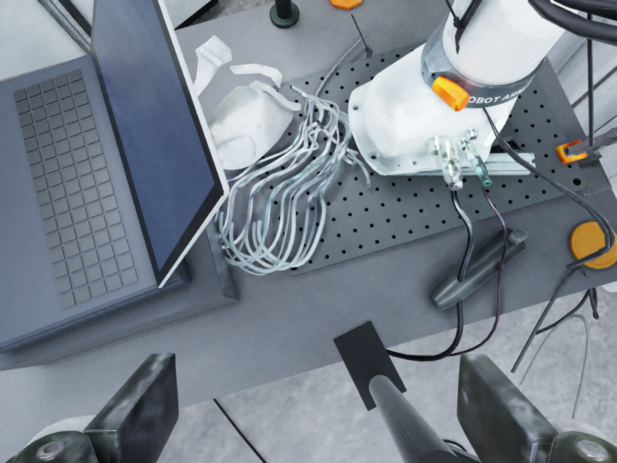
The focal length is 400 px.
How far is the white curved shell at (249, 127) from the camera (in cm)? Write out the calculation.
Actual span ≈ 9.6 cm
Edge pixels: (219, 105), (273, 145)
Span in the image = sqrt((273 - 219)^2 + (145 - 105)^2) = 67 px
Distance from the camera = focal length * actual span / span in the image = 400 * 9.6 / 67 = 57.3 cm
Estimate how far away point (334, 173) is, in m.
0.582
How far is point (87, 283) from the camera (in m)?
0.469
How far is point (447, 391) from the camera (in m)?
1.342
